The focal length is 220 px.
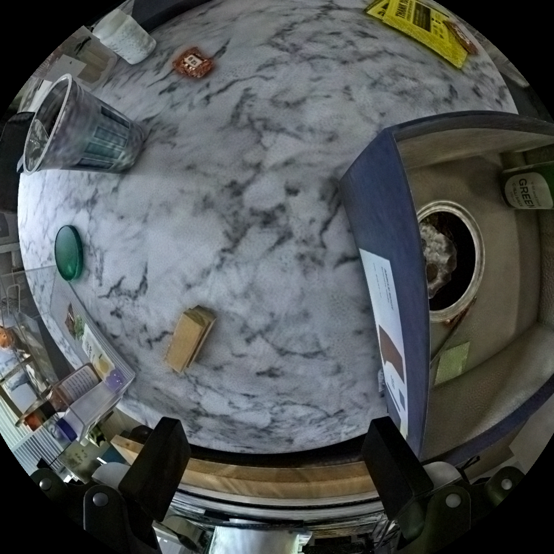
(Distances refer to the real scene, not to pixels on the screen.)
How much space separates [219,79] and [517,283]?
1.453ft

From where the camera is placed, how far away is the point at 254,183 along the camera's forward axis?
7.44 inches

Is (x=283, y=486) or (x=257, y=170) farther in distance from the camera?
(x=283, y=486)

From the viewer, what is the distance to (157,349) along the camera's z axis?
9.61 inches

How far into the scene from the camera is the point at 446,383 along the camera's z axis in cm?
20.0

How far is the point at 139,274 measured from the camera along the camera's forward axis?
8.85 inches

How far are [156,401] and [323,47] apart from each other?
20.85 inches

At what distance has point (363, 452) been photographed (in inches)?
2.48

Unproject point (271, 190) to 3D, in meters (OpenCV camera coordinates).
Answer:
(-0.005, -0.079, 0.188)

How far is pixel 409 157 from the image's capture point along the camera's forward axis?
124mm

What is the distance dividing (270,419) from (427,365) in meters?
0.23

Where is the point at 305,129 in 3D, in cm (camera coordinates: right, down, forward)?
(2.7, -13.8, 17.2)

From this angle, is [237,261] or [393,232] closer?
[393,232]

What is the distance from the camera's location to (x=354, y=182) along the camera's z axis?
0.405ft

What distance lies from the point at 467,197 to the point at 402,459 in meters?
0.24

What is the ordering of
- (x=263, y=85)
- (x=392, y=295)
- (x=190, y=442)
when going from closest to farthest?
1. (x=392, y=295)
2. (x=263, y=85)
3. (x=190, y=442)

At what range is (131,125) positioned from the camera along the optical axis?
0.531ft
